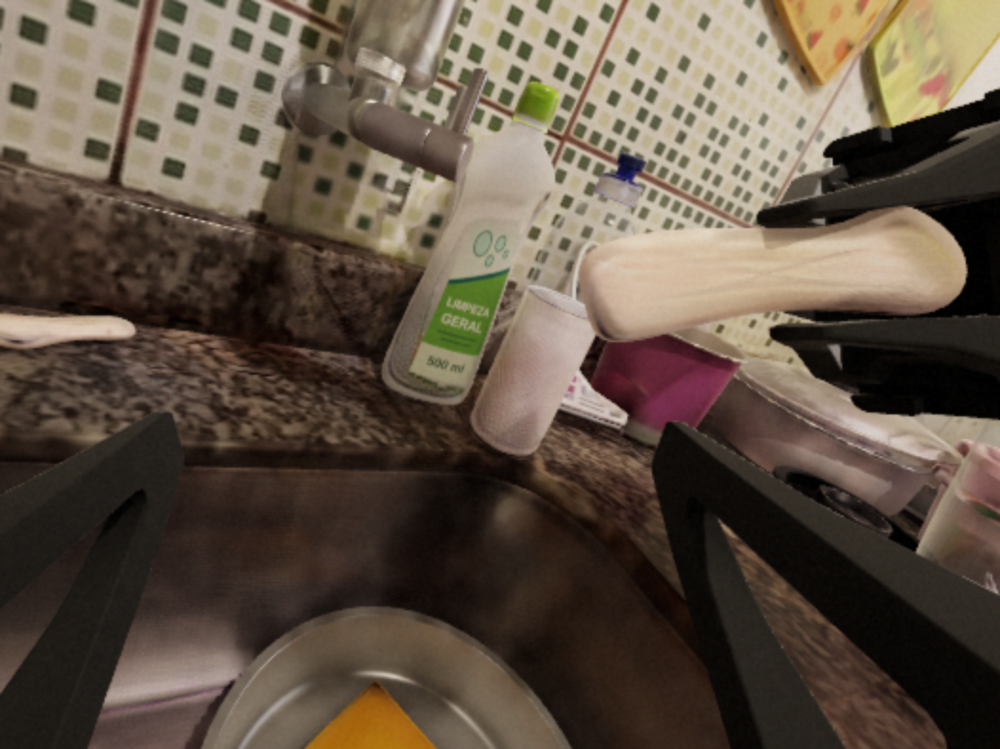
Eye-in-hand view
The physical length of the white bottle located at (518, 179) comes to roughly 21 cm.
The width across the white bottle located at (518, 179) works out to 6 cm.
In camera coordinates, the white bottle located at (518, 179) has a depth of 36 cm.
